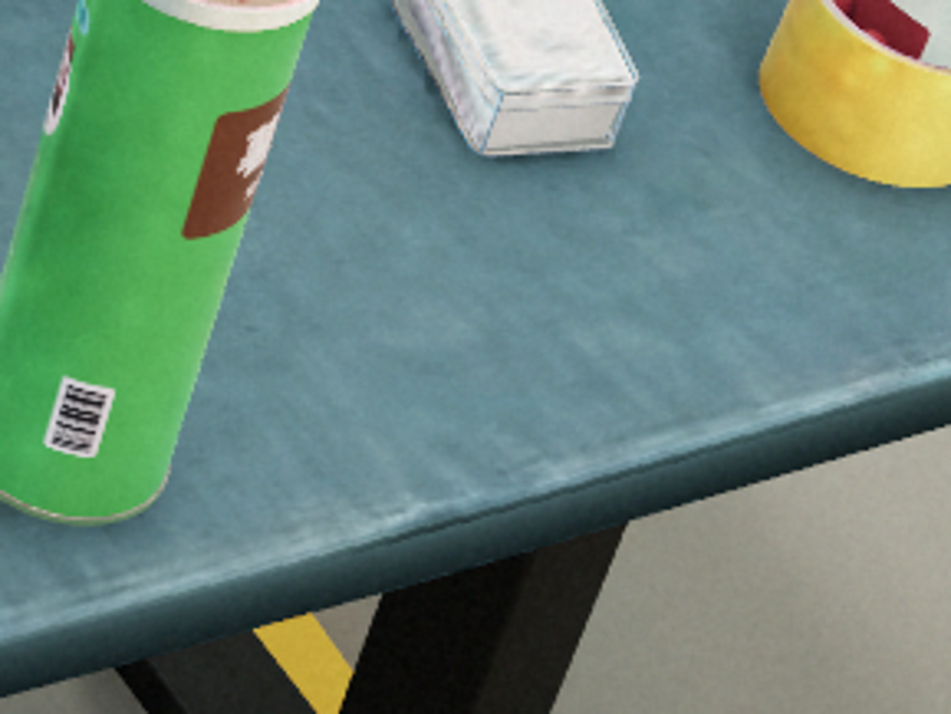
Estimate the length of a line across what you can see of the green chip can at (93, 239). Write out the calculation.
Physical size ≈ 6.4 cm
Endpoints: (19, 217), (227, 280)
Size in the image = sqrt((227 - 19)^2 + (280 - 217)^2) = 217 px
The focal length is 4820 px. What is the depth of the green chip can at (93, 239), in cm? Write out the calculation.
Depth = focal length * physical size / size in the image = 4820 * 6.4 / 217 = 142.2 cm
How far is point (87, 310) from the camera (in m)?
1.420
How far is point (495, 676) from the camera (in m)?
2.274
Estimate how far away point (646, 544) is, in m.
2.718
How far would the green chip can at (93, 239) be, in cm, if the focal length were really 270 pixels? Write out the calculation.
Depth = focal length * physical size / size in the image = 270 * 6.4 / 217 = 8.0 cm
